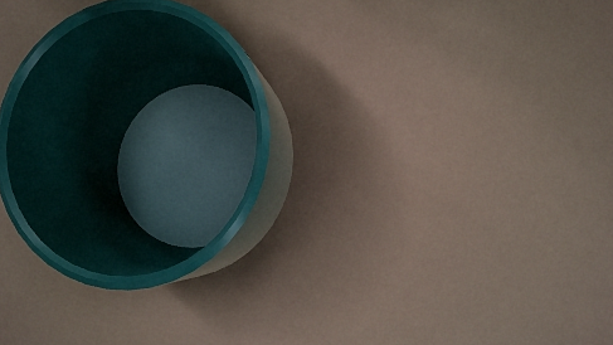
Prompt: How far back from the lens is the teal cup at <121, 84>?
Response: approx. 0.390 m

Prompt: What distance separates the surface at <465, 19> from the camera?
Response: approx. 0.382 m

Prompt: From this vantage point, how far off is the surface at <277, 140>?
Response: approx. 0.352 m

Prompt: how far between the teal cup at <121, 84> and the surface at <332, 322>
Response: approx. 0.077 m

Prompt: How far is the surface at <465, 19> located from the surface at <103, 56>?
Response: approx. 0.086 m

